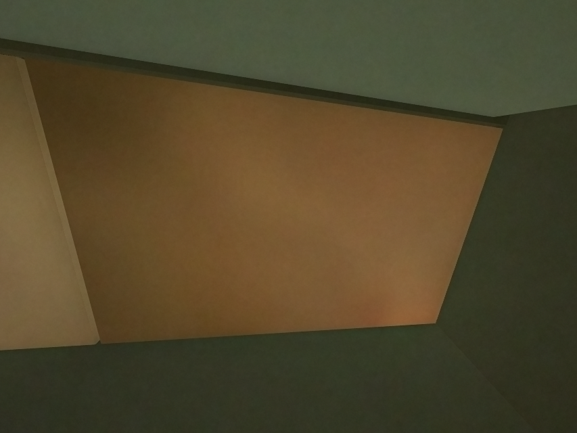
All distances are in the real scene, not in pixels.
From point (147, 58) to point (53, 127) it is 4in.
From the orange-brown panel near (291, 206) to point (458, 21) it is 7in.
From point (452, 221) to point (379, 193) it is 4in.
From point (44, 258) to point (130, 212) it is 4in.
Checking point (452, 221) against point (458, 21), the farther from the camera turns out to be point (452, 221).
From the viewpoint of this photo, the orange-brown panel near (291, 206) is 9in away.
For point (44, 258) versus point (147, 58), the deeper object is point (44, 258).
